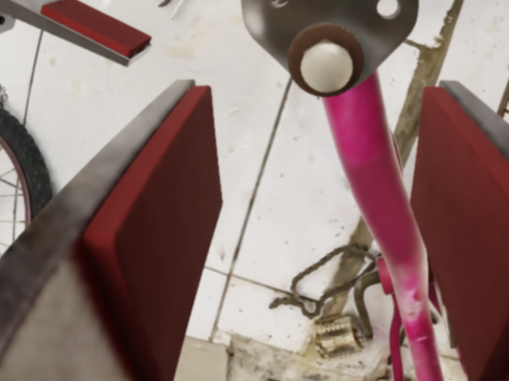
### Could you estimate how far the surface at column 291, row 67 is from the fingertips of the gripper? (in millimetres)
51 millimetres

